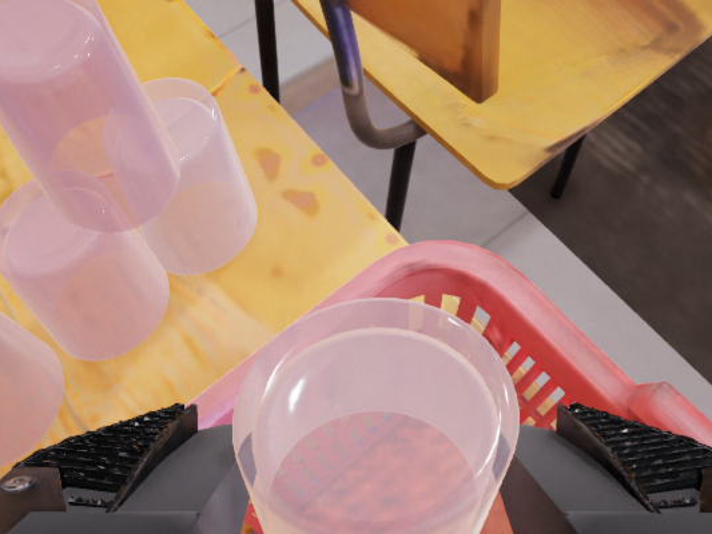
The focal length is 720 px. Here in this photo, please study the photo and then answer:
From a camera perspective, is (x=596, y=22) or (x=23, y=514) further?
(x=596, y=22)

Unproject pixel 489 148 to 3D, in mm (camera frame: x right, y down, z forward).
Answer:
(113, -100, 604)

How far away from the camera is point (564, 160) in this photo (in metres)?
1.018

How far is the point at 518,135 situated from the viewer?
0.609 metres

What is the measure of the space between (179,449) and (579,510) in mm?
82

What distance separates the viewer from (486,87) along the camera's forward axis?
429mm

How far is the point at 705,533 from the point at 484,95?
361 millimetres

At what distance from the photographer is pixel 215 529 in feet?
0.403

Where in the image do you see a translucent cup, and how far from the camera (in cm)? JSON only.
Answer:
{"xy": [418, 407], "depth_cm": 13.7}

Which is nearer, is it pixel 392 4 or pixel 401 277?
pixel 401 277

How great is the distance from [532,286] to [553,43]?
18.36 inches

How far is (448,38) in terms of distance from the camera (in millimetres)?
409

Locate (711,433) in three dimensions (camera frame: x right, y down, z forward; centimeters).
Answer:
(11.1, 5.2, 22.4)

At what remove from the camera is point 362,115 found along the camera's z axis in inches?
21.80

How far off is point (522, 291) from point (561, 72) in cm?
43.9

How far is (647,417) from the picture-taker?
0.778ft

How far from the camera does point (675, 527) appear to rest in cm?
10.4

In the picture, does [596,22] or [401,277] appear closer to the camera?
[401,277]
